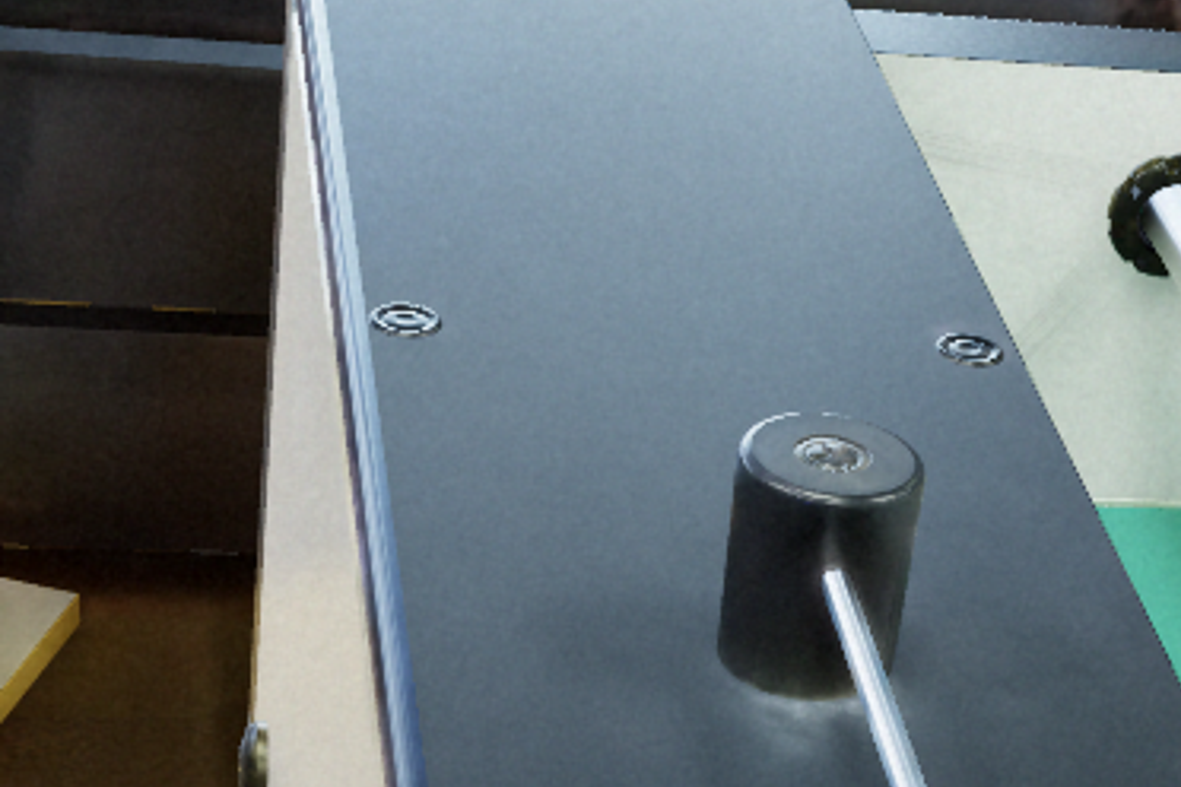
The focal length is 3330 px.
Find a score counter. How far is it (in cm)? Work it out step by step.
Position in the image: (827, 522)
Edge pixels: (718, 632), (901, 624)
Apparent span = sqrt((901 - 718)^2 + (632 - 624)^2) = 183 px
Actual span ≈ 2.6 cm
Distance from the camera = focal length * actual span / apparent span = 3330 * 2.6 / 183 = 47.3 cm
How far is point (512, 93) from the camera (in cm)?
64.6
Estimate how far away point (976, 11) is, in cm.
198.2
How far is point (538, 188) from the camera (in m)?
0.609
